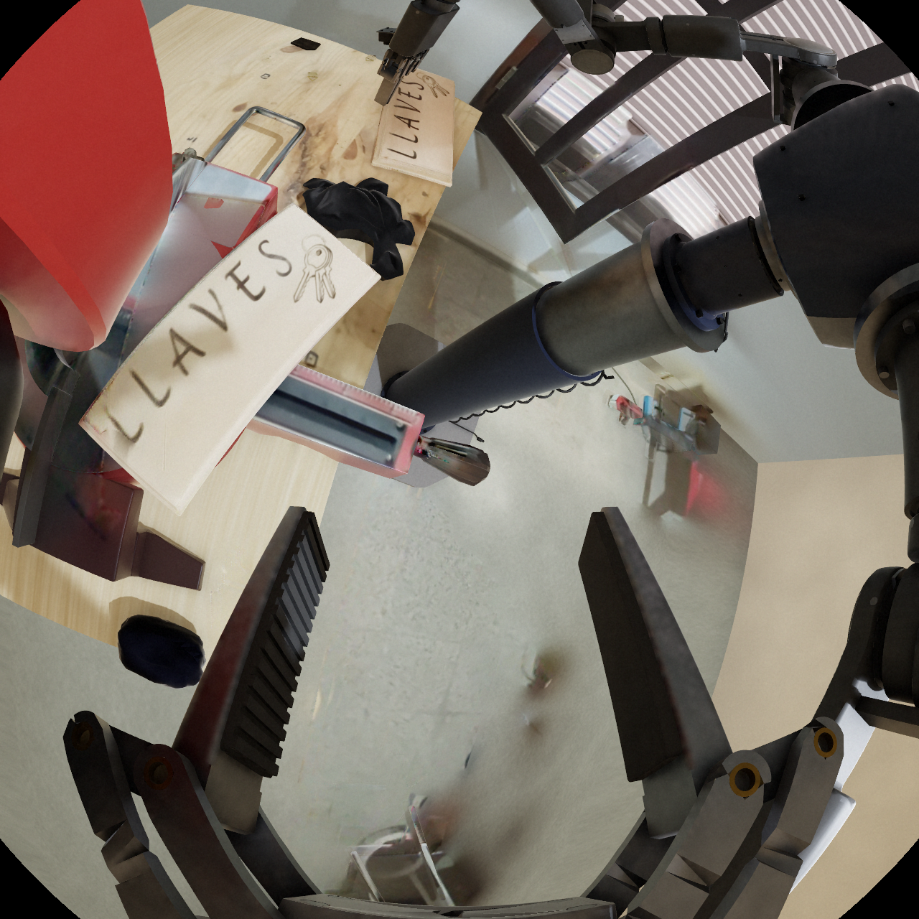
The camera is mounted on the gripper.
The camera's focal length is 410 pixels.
To be in line with the point at column 351, row 286, the fingertips should slide 10.1 centimetres left.
Counting only the direction the gripper points, the point at column 351, row 286 is ahead of the jaw tips by 30.1 centimetres.
From the fingertips, the distance to the point at column 334, row 284 comes to 31.7 centimetres.
I need to move sideways to line up with the point at column 144, row 474, and the move is 25.4 centimetres left.
The estimated depth of the point at column 144, row 474 from the camera is 26.5 centimetres.
